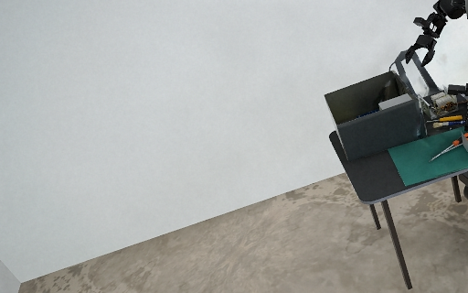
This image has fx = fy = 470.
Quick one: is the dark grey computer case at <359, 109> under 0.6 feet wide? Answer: no
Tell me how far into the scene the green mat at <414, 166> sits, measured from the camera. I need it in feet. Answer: 7.1
